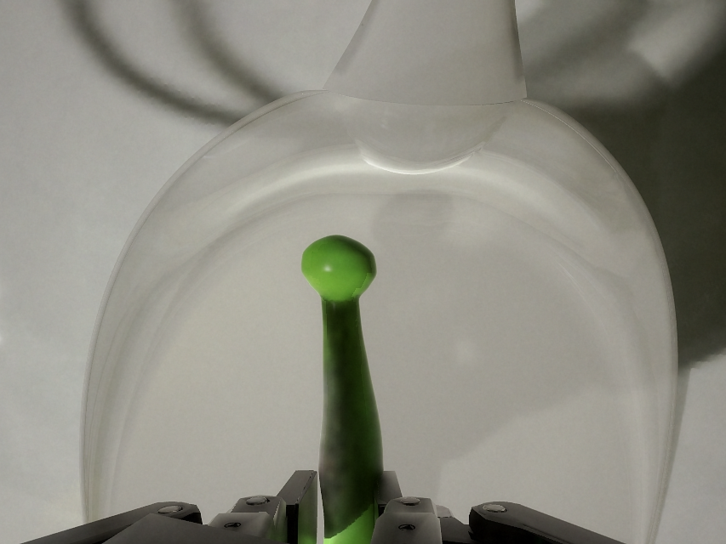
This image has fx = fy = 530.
I'm wondering how far point x=668, y=507 is from point x=384, y=474. Use inches. Roughly is fine.
5
Quick one: point x=668, y=507 nearer the lens than point x=20, y=226?
no
Compute the depth of point x=62, y=463 in camera coordinates. Use inches. Roughly is fine.
7
